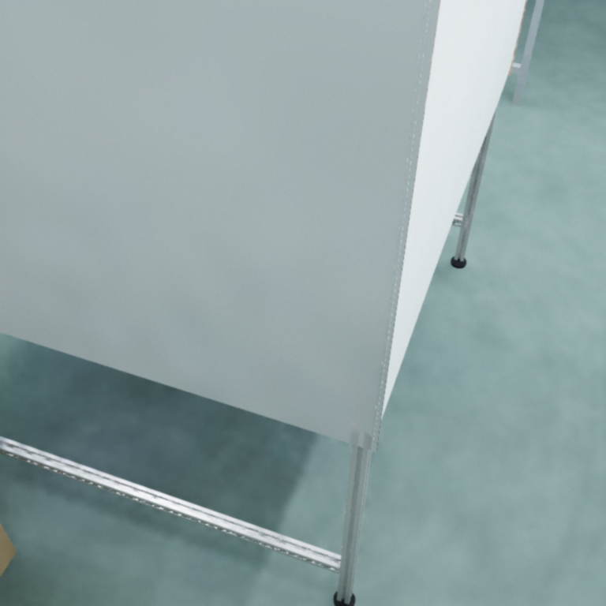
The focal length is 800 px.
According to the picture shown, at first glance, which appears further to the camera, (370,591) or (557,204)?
(557,204)

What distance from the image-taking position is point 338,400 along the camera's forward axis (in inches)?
50.58

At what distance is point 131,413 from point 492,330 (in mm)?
1105

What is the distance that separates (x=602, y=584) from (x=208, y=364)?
119.1cm

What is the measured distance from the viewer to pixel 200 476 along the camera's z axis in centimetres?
210.7

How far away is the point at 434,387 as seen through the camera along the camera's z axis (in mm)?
2310

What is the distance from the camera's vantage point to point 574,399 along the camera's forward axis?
2.284 metres

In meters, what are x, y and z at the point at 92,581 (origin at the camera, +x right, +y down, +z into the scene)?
(-0.500, 0.664, 1.912)

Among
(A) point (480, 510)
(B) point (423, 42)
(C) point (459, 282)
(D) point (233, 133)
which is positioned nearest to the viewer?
(B) point (423, 42)

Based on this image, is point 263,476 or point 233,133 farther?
point 263,476

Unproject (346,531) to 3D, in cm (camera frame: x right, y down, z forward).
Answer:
(8.6, 45.7, 160.7)

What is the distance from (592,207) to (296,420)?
1.888m

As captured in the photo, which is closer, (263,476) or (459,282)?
(263,476)

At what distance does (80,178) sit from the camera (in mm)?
1127

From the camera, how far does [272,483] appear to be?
6.873ft

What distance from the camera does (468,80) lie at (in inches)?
47.21

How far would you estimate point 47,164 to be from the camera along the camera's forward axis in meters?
1.131

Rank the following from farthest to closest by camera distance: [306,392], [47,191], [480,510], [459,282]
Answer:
1. [459,282]
2. [480,510]
3. [306,392]
4. [47,191]

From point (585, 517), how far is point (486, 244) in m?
1.011

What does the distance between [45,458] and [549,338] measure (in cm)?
148.3

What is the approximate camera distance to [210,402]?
2267mm

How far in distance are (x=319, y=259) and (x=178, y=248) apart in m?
0.221

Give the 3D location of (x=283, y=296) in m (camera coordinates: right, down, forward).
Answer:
(-0.028, -0.010, 1.151)
